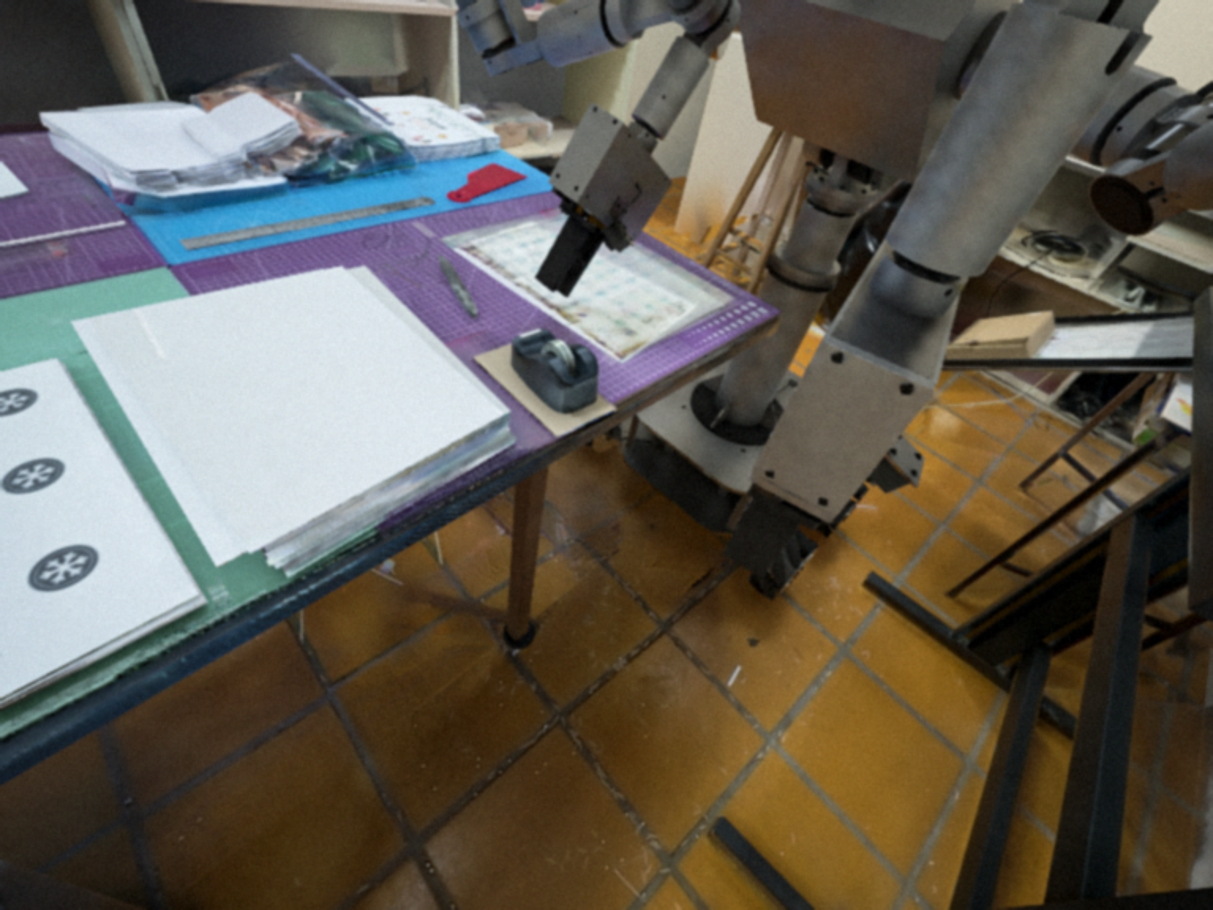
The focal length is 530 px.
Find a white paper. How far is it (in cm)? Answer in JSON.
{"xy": [332, 397], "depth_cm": 43.0}
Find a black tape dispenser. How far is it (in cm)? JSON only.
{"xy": [550, 365], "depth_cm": 49.7}
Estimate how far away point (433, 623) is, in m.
1.176
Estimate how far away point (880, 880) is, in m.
0.982
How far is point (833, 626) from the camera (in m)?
1.338
